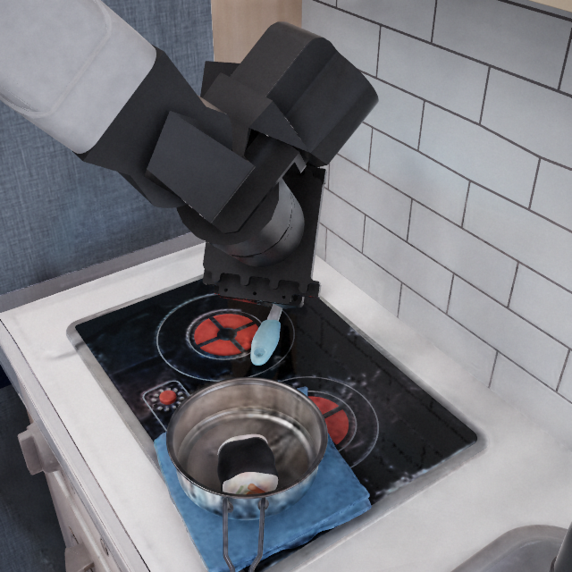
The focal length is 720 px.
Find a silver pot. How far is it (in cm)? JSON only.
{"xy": [243, 415], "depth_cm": 48.6}
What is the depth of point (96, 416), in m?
0.501
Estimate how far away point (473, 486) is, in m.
0.453
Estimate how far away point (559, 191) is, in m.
0.415
